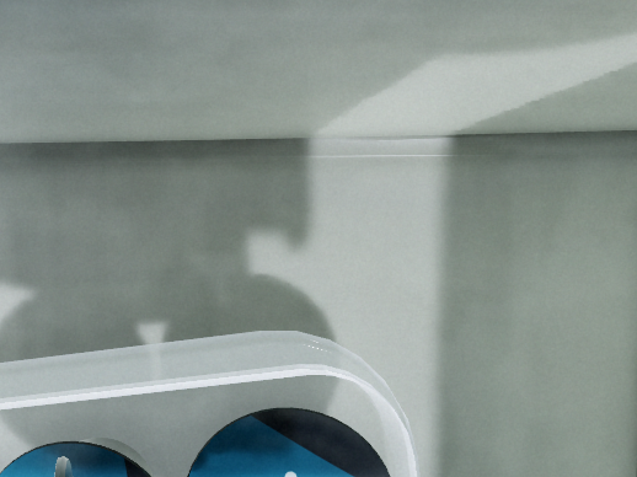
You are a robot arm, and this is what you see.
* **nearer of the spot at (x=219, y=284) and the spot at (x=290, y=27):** The spot at (x=290, y=27).
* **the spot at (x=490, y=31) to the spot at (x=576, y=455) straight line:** 10.4 centimetres.
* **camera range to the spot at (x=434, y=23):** 8.8 centimetres.
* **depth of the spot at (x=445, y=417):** 15.9 centimetres.
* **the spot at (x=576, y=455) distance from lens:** 16.1 centimetres.
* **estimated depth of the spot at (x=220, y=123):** 13.4 centimetres.
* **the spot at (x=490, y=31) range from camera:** 9.3 centimetres.
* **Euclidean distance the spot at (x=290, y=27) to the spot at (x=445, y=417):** 10.1 centimetres.
